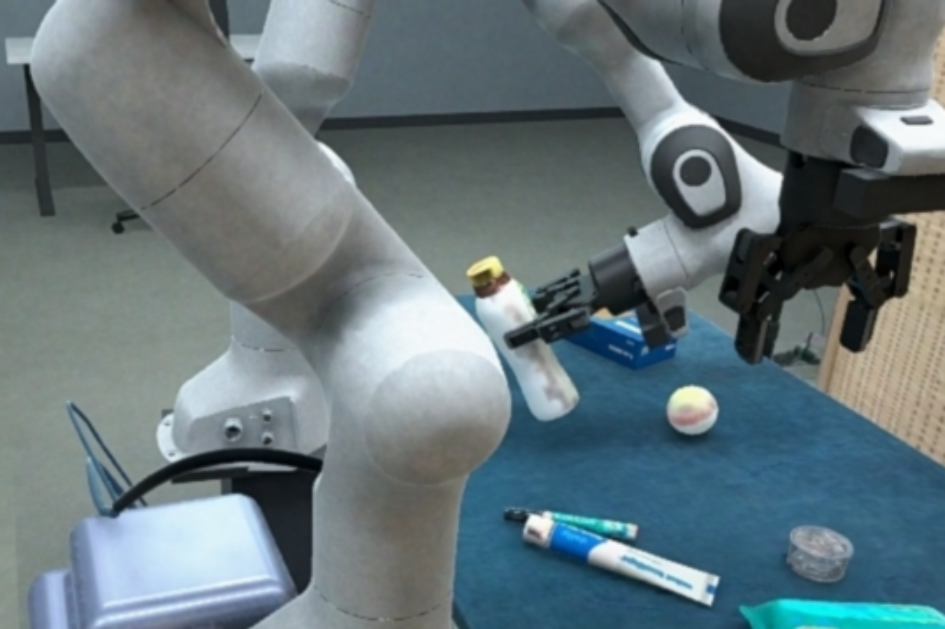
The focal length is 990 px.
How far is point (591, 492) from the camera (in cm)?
116.8
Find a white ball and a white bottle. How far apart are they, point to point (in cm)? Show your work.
White ball: pixel (687, 404), depth ≈ 127.3 cm
White bottle: pixel (501, 313), depth ≈ 116.9 cm
Offset across the image ≈ 27.8 cm
Depth offset = 127.3 − 116.9 = 10.4 cm
Total distance = √(offset across the image² + depth offset²) = √(27.8² + 10.4²) = 29.7 cm
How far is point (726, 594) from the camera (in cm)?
99.6
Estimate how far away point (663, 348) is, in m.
1.51
